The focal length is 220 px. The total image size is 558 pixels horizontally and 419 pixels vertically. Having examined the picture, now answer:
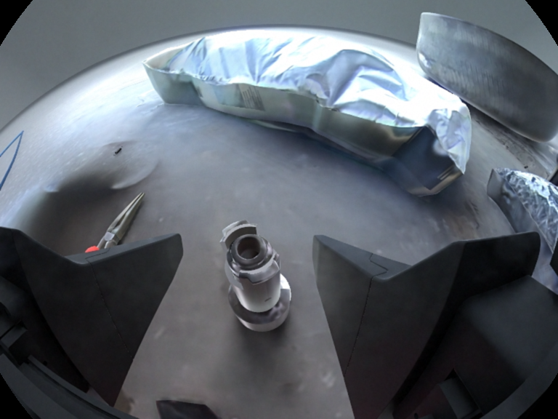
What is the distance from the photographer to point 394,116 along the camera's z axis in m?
0.21

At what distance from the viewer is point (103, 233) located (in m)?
0.21

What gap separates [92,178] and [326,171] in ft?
1.22

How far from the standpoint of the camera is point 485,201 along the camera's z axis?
24.3 centimetres

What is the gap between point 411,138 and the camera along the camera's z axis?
21.0 cm

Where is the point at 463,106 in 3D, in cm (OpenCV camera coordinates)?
(21.0, -11.7, 17.3)

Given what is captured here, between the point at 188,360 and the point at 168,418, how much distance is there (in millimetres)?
51

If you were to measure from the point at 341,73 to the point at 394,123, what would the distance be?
11.0 cm

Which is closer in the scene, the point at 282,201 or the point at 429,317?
the point at 429,317

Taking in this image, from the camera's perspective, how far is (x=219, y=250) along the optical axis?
0.20 meters

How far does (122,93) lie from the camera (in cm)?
61.3

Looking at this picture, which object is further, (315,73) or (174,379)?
(315,73)

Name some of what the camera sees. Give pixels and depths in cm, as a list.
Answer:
- red pliers [110, 238]: 19.2 cm
- white sack [430, 120]: 18.2 cm

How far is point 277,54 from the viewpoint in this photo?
0.933ft

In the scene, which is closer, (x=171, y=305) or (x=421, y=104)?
(x=171, y=305)

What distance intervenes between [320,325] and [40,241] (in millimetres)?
392

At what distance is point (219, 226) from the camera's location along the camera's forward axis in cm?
22.1

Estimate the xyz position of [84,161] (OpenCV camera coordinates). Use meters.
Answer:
(-0.394, -0.098, 0.323)
